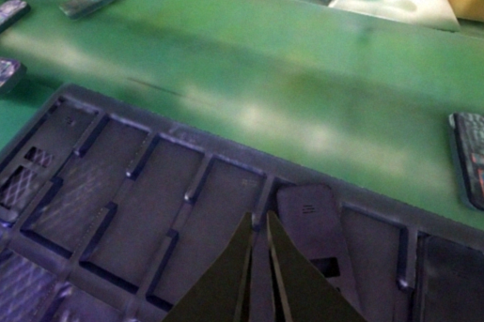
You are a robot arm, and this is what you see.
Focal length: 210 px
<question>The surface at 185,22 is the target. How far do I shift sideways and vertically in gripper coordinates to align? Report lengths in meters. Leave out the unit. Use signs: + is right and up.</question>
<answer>(-0.12, +0.12)</answer>
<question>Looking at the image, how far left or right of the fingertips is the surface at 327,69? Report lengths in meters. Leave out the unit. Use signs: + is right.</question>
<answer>+0.10</answer>
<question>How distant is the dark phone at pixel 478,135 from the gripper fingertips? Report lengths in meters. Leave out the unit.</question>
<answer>0.29</answer>
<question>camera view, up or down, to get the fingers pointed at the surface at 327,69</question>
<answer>up</answer>
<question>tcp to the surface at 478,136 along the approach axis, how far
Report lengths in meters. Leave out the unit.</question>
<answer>0.14</answer>
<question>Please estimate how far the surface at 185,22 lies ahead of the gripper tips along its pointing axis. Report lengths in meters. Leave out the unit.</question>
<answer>0.32</answer>
